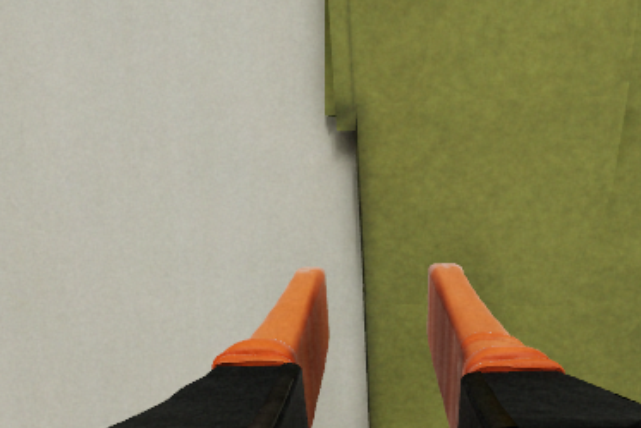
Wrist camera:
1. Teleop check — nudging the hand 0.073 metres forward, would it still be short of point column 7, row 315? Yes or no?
no
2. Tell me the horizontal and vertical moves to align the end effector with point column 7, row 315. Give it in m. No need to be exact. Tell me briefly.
Approximately 0.15 metres to the left and 0.04 metres down.
